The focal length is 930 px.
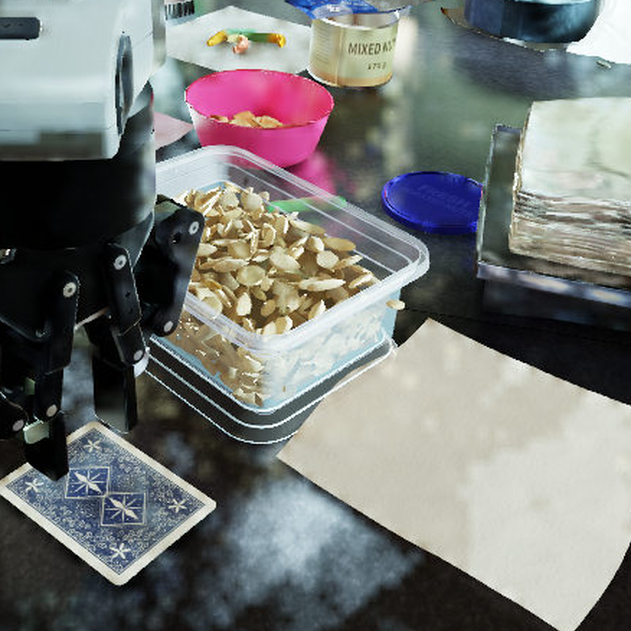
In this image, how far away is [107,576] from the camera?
16.23 inches

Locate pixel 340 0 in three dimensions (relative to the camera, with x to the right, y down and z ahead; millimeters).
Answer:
(24, -298, 872)

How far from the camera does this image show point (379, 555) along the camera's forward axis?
0.436 m

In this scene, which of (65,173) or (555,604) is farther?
(555,604)

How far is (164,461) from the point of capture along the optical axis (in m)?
0.475

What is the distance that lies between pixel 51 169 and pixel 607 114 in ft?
1.550

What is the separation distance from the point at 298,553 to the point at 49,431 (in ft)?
0.417

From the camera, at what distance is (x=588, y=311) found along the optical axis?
59.1 centimetres

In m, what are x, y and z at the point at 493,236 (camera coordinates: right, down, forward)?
(0.117, -0.052, 0.607)

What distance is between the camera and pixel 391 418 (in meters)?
0.508

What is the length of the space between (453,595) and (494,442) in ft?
0.335

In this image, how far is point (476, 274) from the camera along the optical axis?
57.7 cm

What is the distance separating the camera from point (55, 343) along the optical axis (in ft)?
1.189

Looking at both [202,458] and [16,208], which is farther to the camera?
[202,458]

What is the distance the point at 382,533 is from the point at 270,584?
0.201ft

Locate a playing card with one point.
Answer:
(128, 497)

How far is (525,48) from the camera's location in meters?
1.020

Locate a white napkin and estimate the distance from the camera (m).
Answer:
(471, 461), 0.485 m

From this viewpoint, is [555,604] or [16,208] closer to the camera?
[16,208]
